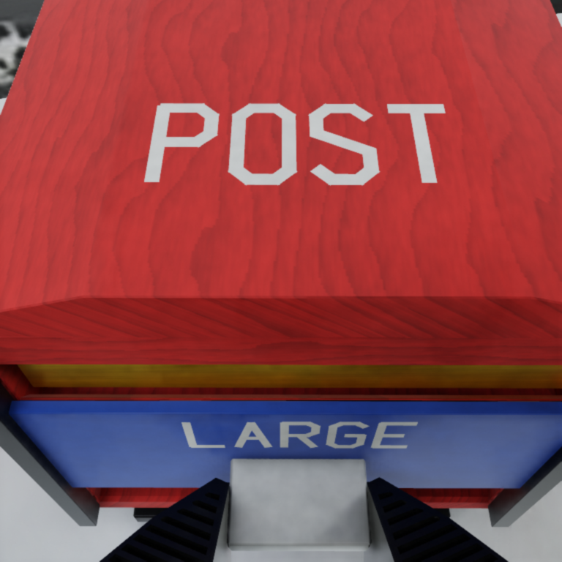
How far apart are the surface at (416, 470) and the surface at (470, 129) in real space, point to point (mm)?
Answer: 95 mm.
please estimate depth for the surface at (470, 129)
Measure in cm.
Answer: 13.8 cm.
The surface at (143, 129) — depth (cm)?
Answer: 13.8 cm.
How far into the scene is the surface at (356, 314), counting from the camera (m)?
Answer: 0.117 m.
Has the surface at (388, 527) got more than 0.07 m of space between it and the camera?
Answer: Yes.
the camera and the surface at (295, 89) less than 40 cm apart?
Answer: Yes.
